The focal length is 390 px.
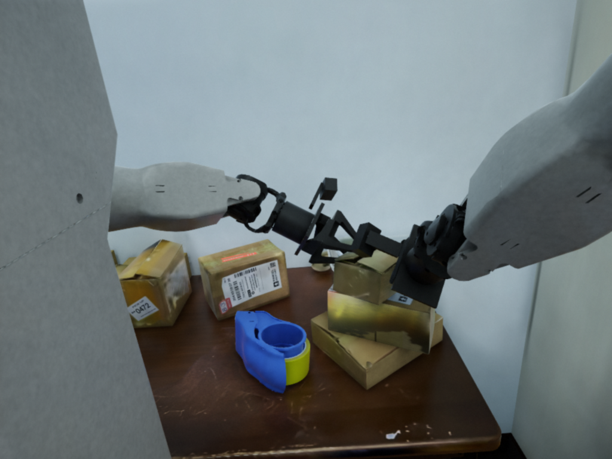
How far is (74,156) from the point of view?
284 mm

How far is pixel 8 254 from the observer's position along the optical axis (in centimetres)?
22.0

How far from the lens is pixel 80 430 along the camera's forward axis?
27.0cm

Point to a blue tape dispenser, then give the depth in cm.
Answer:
(287, 355), 62.2 cm

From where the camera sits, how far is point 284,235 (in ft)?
2.13

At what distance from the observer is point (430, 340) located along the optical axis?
607 millimetres

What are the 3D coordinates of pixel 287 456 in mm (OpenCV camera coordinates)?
(-25, 309, 524)

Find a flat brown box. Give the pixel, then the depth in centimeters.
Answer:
(349, 352), 62.9 centimeters

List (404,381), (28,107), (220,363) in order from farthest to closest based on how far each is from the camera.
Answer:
1. (220,363)
2. (404,381)
3. (28,107)

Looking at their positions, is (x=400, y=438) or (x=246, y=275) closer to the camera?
(x=400, y=438)

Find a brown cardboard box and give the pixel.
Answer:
[243, 281]

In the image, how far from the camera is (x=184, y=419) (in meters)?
0.59

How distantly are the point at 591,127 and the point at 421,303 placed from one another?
39.1cm

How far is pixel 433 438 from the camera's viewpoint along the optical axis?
52.3cm

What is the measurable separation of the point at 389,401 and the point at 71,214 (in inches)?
20.05

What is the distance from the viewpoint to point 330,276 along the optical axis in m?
0.97

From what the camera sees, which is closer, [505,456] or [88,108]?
[88,108]

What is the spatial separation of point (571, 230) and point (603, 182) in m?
0.05

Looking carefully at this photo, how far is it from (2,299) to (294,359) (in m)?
0.46

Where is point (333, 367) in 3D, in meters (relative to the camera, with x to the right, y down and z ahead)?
(0.047, 0.238, 0.668)
